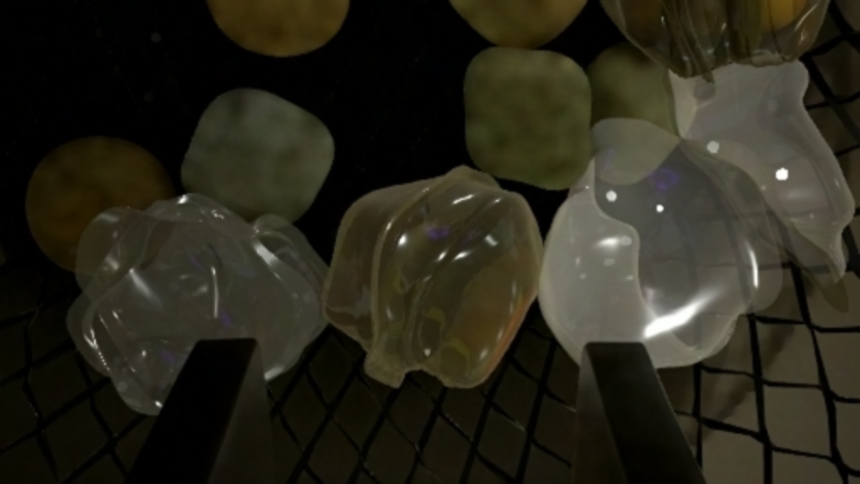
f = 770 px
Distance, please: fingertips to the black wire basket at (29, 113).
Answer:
8.8 cm
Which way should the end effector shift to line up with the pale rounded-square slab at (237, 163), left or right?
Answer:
left
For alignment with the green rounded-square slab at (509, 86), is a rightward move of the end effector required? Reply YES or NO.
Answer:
YES
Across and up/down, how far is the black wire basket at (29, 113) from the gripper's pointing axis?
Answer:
left: 6.7 cm, then up: 2.4 cm
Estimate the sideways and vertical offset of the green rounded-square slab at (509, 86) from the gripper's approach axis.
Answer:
right: 1.5 cm, then up: 2.8 cm
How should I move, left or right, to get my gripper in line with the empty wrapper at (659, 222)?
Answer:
right
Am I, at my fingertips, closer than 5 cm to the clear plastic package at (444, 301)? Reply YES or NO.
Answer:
YES
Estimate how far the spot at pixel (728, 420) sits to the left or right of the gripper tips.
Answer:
right: 7.3 cm
